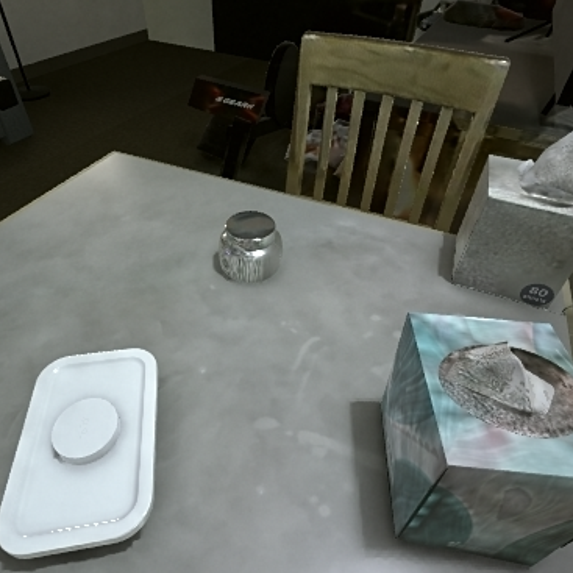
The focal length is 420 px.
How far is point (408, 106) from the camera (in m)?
1.088
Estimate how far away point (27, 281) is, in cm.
51.4
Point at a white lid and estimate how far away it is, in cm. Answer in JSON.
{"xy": [77, 423], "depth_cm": 33.4}
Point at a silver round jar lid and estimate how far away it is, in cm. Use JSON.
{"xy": [253, 228], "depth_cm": 50.1}
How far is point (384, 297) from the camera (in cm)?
50.7
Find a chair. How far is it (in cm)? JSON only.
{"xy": [406, 69], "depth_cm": 87.9}
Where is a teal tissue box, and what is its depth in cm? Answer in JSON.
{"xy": [459, 461], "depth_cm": 23.1}
